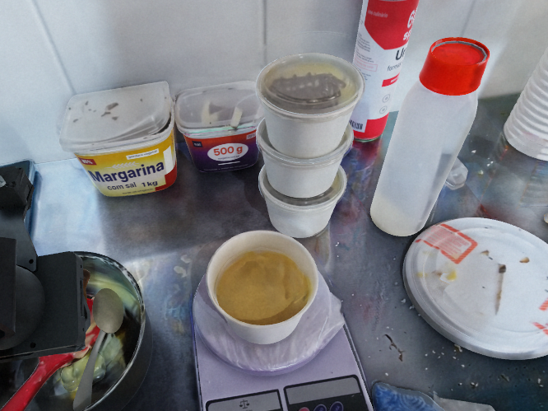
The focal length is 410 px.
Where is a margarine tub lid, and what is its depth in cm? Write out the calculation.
Location: (94, 111)
Endpoints: (61, 126), (171, 108)
Apparent size = √((171 − 61)² + (126 − 108)²) = 111 px
Actual size ≈ 14.6 cm
Depth = focal length × actual size ÷ apparent size = 410 × 14.6 ÷ 111 = 53.9 cm
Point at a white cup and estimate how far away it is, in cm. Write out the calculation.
Location: (249, 286)
Endpoints: (230, 238), (296, 325)
Apparent size = √((296 − 230)² + (325 − 238)²) = 109 px
Actual size ≈ 10.2 cm
Depth = focal length × actual size ÷ apparent size = 410 × 10.2 ÷ 109 = 38.4 cm
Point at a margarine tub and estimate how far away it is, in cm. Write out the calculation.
Location: (137, 160)
Endpoints: (95, 184), (174, 139)
Apparent size = √((174 − 95)² + (184 − 139)²) = 91 px
Actual size ≈ 13.0 cm
Depth = focal length × actual size ÷ apparent size = 410 × 13.0 ÷ 91 = 58.6 cm
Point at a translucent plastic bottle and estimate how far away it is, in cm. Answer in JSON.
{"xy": [414, 159], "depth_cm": 41.1}
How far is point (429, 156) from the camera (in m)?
0.401
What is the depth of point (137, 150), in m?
0.523
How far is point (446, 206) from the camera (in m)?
0.526
